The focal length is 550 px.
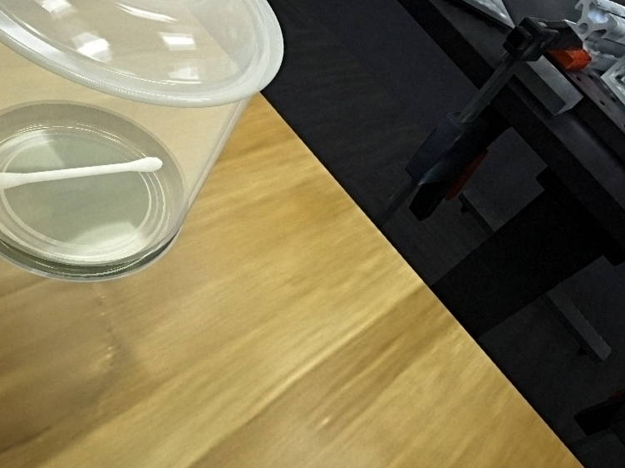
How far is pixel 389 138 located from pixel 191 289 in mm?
1613

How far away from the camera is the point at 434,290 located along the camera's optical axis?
59.9cm

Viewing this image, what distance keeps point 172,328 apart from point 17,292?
0.055 metres

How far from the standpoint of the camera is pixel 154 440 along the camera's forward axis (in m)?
0.182

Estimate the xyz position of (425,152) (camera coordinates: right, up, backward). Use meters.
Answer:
(0.089, 0.065, -0.431)

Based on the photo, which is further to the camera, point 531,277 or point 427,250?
point 427,250

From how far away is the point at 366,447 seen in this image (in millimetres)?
217

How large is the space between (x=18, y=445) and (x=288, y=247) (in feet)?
0.447

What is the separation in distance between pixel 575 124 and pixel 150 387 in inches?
14.17

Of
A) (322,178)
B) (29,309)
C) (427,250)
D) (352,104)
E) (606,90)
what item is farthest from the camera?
(352,104)

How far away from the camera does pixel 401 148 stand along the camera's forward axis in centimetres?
177.3

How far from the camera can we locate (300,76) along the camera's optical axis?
1.746 meters

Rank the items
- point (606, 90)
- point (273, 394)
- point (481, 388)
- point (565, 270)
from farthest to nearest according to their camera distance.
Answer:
point (565, 270), point (606, 90), point (481, 388), point (273, 394)

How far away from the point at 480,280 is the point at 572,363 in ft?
3.816

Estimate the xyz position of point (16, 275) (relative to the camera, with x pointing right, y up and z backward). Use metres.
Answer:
(-0.105, -0.015, -0.193)

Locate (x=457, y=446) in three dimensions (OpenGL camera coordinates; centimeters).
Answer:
(6.3, -9.3, -23.8)

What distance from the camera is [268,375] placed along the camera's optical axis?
8.50 inches

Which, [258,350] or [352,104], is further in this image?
[352,104]

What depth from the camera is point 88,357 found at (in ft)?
0.617

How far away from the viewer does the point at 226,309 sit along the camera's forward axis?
22.5 centimetres

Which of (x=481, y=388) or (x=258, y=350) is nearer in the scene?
(x=258, y=350)

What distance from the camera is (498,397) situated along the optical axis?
26.7 centimetres

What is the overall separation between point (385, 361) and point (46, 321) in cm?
14.1
